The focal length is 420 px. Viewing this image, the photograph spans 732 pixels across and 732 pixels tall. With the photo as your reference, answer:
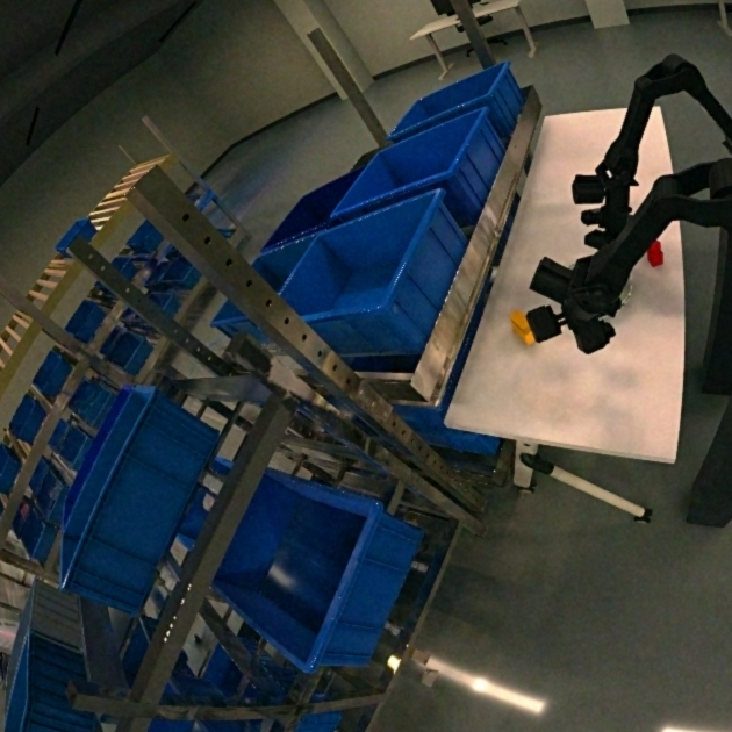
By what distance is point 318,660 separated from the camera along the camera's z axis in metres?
0.610

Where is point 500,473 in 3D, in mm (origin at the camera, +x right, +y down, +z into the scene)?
(391, 319, 1163)

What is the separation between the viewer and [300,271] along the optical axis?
3.797 feet

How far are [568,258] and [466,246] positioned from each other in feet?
0.950

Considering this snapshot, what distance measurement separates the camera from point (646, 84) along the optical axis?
1.708 ft

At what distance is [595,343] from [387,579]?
597mm

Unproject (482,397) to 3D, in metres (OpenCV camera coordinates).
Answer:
(0.256, 0.071, 0.896)

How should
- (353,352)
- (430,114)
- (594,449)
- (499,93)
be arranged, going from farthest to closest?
(430,114), (499,93), (353,352), (594,449)

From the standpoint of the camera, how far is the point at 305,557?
1003 mm

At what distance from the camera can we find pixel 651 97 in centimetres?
53.4

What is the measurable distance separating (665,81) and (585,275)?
42.9 cm

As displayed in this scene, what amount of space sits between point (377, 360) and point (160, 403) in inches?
35.06

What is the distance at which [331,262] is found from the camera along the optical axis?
1.232m

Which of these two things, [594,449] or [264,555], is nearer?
[594,449]

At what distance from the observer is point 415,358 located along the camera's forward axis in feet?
4.790

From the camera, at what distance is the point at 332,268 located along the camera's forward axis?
1.234 m

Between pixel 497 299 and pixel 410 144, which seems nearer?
pixel 497 299
